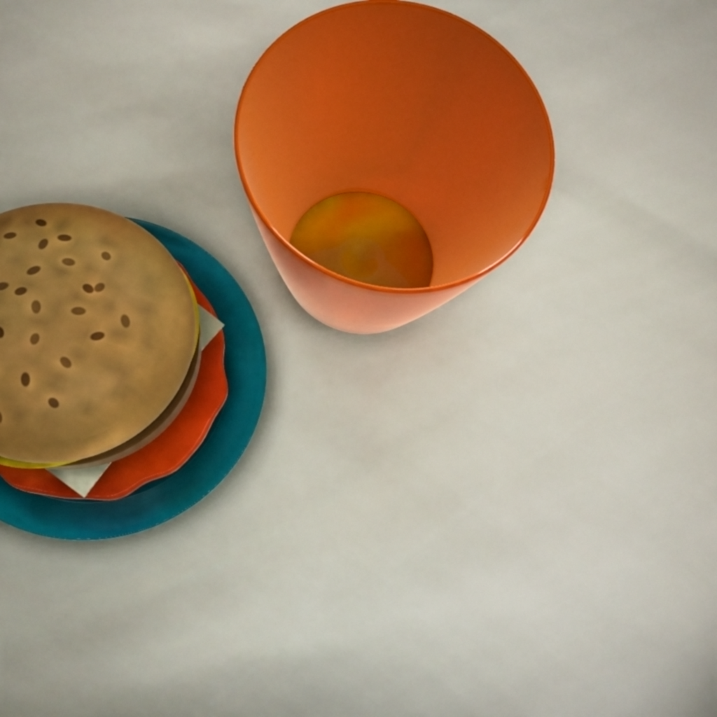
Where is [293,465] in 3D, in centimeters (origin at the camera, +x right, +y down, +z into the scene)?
(-2.0, 3.3, 25.8)

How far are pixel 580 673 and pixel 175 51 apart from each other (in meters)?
0.243

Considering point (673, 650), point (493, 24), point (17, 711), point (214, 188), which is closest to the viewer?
point (17, 711)

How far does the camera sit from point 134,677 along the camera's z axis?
9.37 inches

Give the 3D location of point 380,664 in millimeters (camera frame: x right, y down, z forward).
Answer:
(6, 90, 246)

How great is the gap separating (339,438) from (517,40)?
162mm

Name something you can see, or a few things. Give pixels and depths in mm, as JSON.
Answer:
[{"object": "orange cup", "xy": [355, 129], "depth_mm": 254}]

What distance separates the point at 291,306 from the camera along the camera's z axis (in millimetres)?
271

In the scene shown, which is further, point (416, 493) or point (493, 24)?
point (493, 24)

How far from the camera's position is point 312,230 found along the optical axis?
27.7 centimetres

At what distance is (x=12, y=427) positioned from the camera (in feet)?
0.628

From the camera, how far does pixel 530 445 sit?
0.879 ft

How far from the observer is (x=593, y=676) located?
251 millimetres

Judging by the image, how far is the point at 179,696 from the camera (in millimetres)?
238

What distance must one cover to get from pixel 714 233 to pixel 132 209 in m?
0.201

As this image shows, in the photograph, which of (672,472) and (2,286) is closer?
(2,286)

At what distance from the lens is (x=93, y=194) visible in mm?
274
